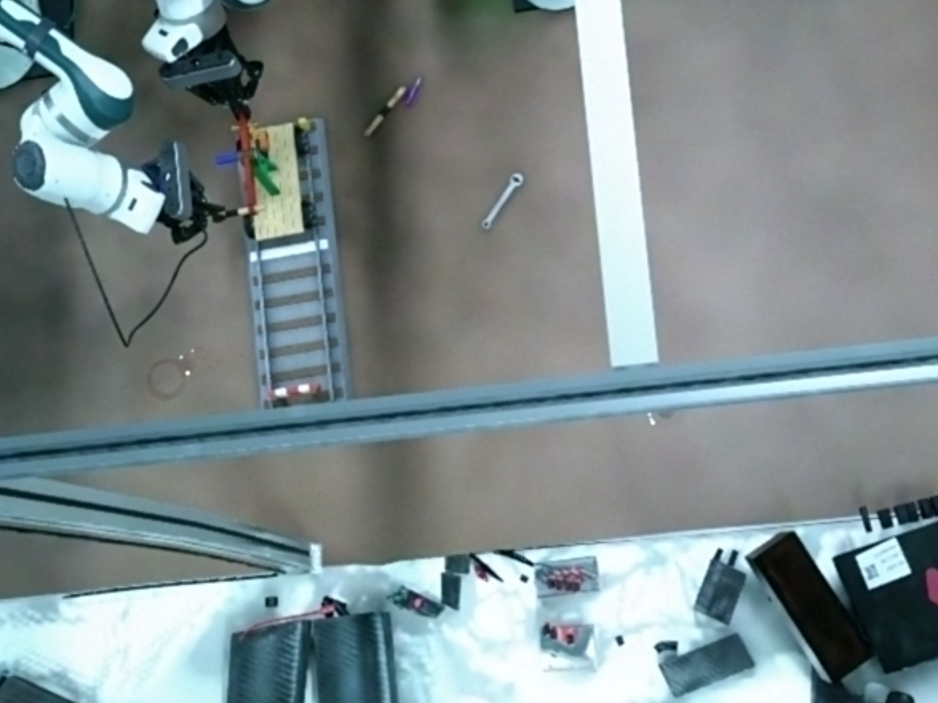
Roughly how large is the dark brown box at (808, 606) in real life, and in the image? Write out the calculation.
True size ≈ 22.8 cm
Opposite edges: (766, 541), (851, 672)
Size in the image = √((851 - 766)² + (672 - 541)²) = 156 px
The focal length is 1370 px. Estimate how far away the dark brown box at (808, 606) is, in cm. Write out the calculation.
Distance from the camera = focal length · true size / size in the image = 1370 · 22.8 / 156 = 200.2 cm
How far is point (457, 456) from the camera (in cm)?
226.7
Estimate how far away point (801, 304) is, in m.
2.244
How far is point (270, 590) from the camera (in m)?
2.268
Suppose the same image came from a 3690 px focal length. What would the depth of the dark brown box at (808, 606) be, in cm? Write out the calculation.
Distance from the camera = focal length · true size / size in the image = 3690 · 22.8 / 156 = 539.3 cm
